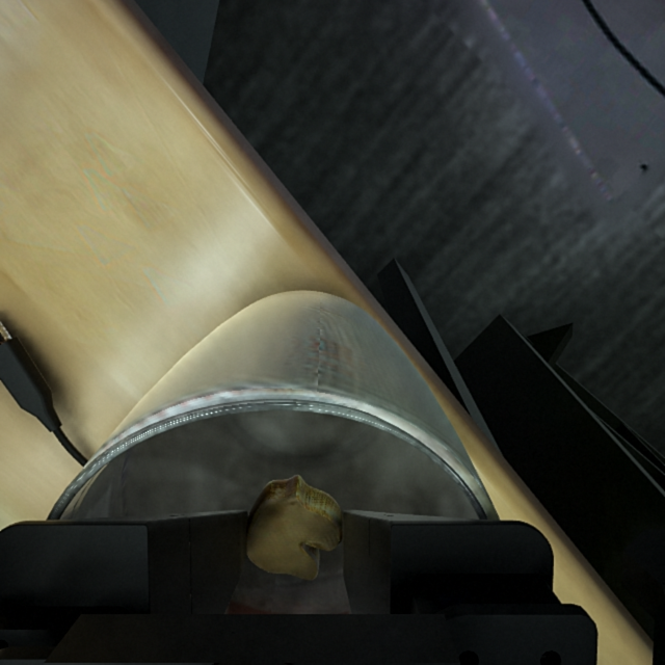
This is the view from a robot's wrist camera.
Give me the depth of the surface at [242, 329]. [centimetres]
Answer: 15.3 cm
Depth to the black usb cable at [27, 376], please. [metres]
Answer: 0.224 m
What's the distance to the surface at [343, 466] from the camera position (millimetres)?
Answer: 234 mm
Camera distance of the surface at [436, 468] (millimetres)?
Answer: 170 mm
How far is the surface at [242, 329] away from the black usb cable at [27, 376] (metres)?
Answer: 0.120 m
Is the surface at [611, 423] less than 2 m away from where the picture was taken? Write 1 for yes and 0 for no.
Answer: 1
